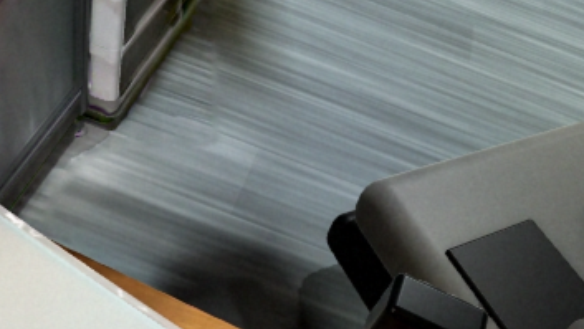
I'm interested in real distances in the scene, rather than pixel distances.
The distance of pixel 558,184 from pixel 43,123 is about 69.7 centimetres.
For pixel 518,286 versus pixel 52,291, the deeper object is pixel 518,286.
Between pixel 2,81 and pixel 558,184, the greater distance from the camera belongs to pixel 558,184.
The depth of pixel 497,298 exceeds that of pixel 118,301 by 42.9 centimetres.
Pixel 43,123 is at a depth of 85.4 centimetres.
